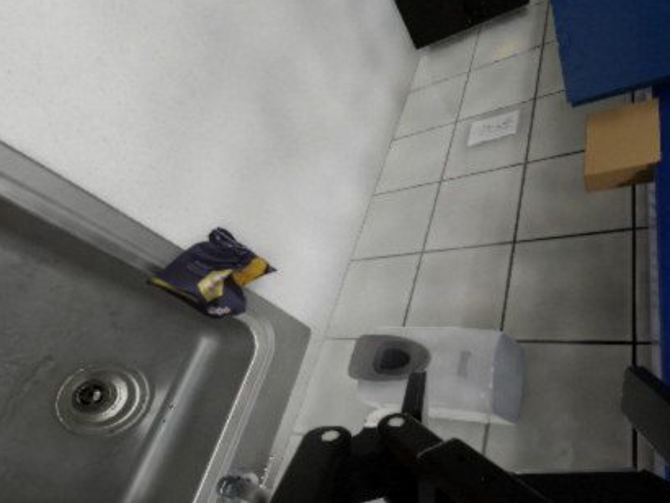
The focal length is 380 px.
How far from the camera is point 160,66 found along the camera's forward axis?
0.71m

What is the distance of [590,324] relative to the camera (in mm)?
474

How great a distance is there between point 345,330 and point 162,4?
1.920ft

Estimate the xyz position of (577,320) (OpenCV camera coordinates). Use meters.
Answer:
(0.374, 0.109, 0.491)

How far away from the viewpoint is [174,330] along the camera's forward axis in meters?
0.77

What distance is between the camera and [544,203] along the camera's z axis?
0.66m

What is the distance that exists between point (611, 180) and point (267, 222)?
63.0 cm

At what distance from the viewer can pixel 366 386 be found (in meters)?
0.57

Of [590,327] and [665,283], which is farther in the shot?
[590,327]

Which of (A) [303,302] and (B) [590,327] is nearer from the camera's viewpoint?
(B) [590,327]

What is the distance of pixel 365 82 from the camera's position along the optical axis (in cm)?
107.7

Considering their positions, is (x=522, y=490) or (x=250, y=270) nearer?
(x=522, y=490)

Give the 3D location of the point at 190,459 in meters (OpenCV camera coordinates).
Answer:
(-0.225, 0.363, 0.665)

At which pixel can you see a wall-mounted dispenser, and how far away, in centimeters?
(393, 360), 54.7 centimeters

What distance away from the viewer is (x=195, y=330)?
2.570 feet

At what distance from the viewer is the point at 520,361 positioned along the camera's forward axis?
50.1 centimetres

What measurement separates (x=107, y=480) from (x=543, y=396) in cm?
68.9

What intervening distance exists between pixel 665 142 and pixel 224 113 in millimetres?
682
